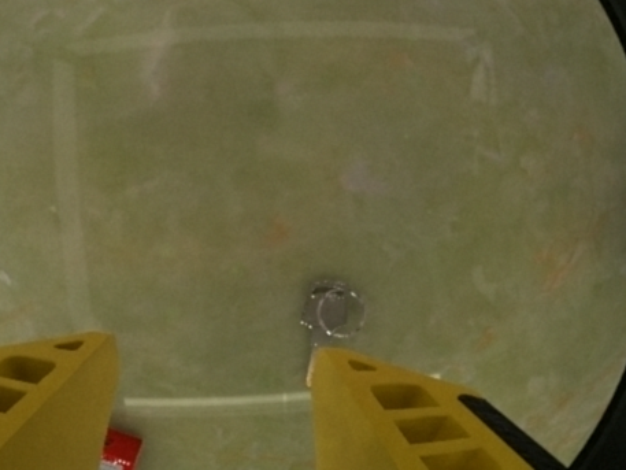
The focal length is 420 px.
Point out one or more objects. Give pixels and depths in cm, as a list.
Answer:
- grey key (332,314): 18.4 cm

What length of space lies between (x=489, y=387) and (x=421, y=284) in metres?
0.08

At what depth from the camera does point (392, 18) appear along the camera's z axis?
0.17 meters

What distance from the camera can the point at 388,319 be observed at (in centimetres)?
19.2

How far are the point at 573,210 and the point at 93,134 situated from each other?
0.24m

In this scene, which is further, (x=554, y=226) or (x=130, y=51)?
(x=554, y=226)

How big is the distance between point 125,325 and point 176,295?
0.095 feet

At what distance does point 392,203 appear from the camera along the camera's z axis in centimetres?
18.2

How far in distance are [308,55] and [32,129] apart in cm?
12.5

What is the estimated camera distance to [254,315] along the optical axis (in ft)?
0.60

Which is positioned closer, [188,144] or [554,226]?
[188,144]

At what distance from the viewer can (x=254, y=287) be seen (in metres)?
0.18

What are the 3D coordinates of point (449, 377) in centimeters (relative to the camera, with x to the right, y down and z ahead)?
(7.2, 7.2, 20.4)

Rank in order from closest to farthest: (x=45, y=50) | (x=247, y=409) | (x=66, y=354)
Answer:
(x=66, y=354)
(x=45, y=50)
(x=247, y=409)

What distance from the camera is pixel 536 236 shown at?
0.20 meters

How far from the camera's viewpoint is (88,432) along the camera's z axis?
7.1 cm

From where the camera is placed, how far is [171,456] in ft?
0.63

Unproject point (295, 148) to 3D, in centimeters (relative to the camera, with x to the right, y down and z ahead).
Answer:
(-0.7, -3.5, 17.1)
